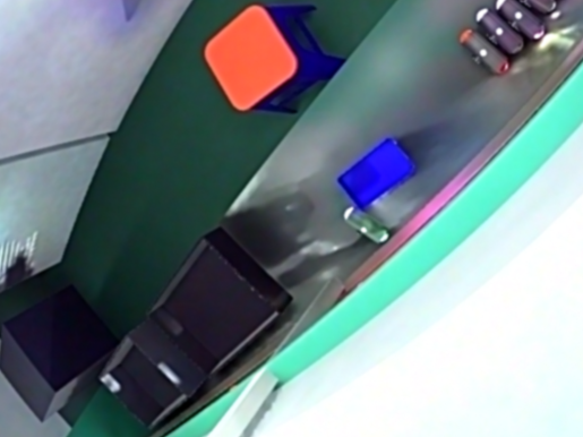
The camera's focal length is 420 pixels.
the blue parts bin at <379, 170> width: 9.7 cm
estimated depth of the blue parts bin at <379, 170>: 97.1 cm
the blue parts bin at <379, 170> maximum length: 16.6 cm
